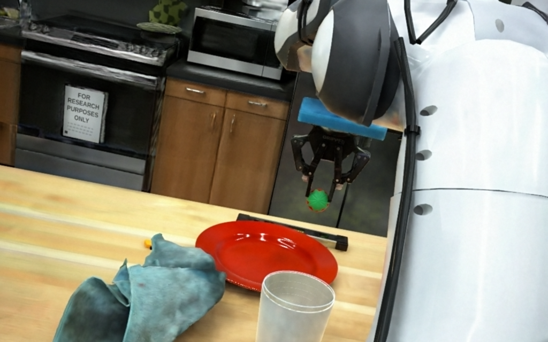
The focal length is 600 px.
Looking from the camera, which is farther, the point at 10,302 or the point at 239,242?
the point at 239,242

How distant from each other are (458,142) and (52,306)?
0.700 meters

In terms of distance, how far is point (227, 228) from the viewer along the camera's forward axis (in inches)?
45.39

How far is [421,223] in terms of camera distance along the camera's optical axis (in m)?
0.350

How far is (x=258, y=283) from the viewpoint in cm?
99.3

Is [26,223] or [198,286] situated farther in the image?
[26,223]

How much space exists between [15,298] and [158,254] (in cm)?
20.9

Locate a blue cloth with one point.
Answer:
(159, 312)

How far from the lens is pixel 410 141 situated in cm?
36.7

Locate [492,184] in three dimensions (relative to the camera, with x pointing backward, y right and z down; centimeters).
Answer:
(-33.5, 12.1, 0.8)

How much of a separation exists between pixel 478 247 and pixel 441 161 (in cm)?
5.4

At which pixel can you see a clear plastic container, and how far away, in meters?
(313,295), 0.835 meters

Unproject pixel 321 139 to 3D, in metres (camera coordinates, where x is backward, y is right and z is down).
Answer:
(-1.002, 0.079, -0.052)

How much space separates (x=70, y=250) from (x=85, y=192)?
24.3cm

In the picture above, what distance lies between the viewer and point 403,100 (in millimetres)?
422

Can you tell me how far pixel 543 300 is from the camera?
1.073ft

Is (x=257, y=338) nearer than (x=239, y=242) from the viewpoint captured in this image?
Yes

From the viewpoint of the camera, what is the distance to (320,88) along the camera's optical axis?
1.556 ft

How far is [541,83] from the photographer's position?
13.94 inches
